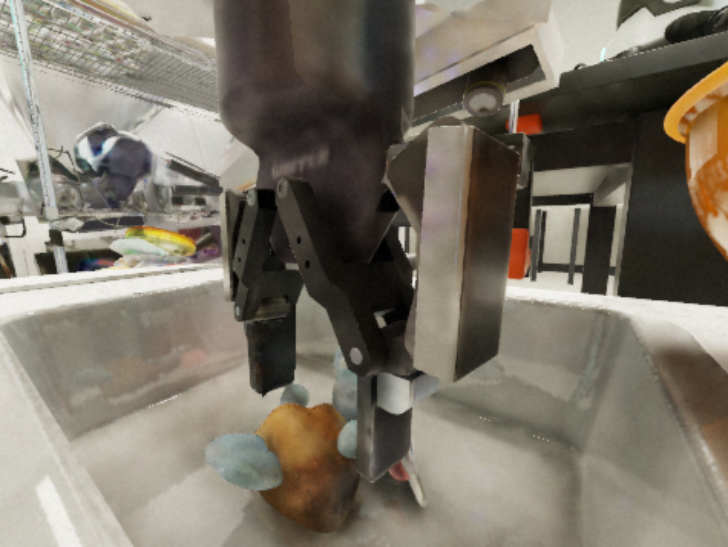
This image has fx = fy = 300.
additional distance pixel [462, 471] beyond the plush toy @ [316, 472] (m) = 0.023
additional distance pixel [118, 247] beyond pixel [178, 425] (m) = 0.730
additional distance pixel [86, 360] beyond pixel [526, 494] (m) = 0.032
camera-to-pixel [288, 227] distance (m) = 0.097
camera depth of pixel [245, 140] (m) = 0.118
distance between the plush toy @ [316, 472] and pixel [86, 360] (m) = 0.137
line length pixel [245, 140] to pixel [178, 425] (m) = 0.150
